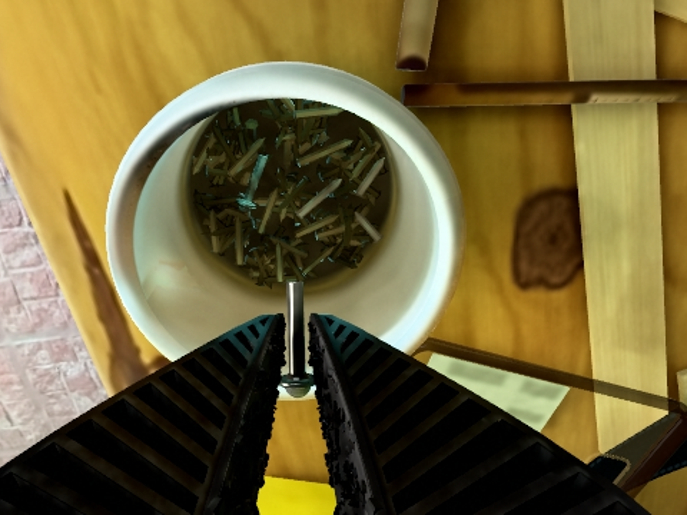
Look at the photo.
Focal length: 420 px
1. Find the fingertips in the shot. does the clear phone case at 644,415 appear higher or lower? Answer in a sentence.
The clear phone case at 644,415 is lower in the shot.
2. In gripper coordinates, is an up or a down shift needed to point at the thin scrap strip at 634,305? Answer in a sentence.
It's down.
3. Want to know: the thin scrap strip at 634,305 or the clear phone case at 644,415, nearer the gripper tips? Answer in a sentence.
The thin scrap strip, it's closer.
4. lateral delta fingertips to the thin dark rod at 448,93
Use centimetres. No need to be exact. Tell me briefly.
About 6 cm to the right.
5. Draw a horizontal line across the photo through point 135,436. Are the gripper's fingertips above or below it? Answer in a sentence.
In the photo, the gripper's fingertips are above point 135,436.
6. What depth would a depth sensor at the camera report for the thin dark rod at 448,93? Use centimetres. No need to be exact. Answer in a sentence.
I'd estimate 16 cm.
